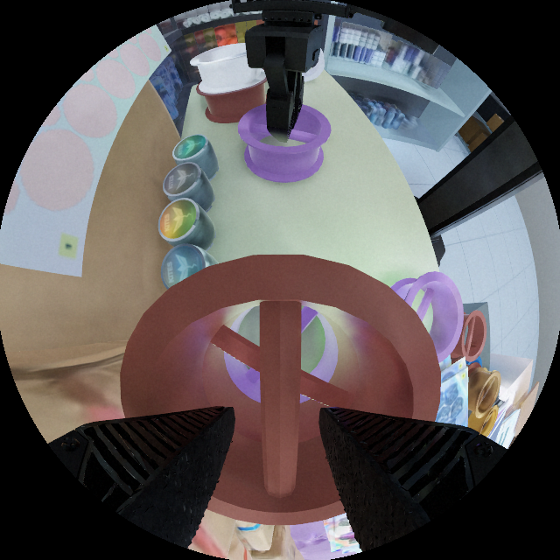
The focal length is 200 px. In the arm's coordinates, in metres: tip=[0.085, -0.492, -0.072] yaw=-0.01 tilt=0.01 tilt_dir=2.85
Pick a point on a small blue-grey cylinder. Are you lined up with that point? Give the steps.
Small blue-grey cylinder: at (182, 176)
Going straight down, the gripper lands at: (277, 409)
Offset right in the picture ≈ -0.122 m
Offset up in the picture ≈ 0.200 m
Picture right, in the arm's axes = (cos(yaw), sin(yaw)) = (cos(-0.01), sin(-0.01)) = (1.000, -0.010)
Picture up, in the arm's axes = (-sin(yaw), cos(yaw)) = (0.010, 1.000)
Move = offset right · picture right + offset up · picture up = -0.122 · (1.000, -0.010) + 0.200 · (0.010, 1.000) = (-0.120, 0.201) m
New position = tip + move = (0.085, -0.492) + (-0.120, 0.201) = (-0.035, -0.291) m
Length of the move = √((-0.120)² + 0.201²) = 0.234 m
Lined up (within 0.02 m)? 0.234 ≥ 0.02, so no
